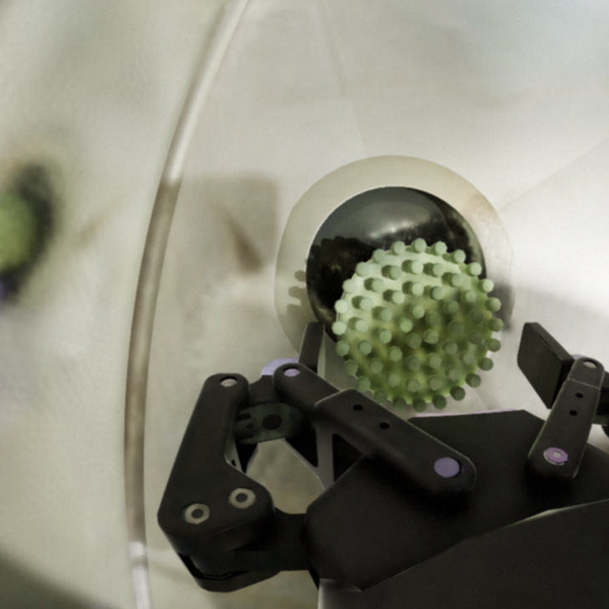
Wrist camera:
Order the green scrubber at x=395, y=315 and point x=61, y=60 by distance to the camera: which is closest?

Point x=61, y=60.

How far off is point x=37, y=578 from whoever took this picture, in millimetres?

95 mm.

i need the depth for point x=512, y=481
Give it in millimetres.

65 mm.

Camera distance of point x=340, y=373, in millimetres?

168 mm.

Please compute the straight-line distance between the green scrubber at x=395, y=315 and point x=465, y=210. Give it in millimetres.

68 mm.

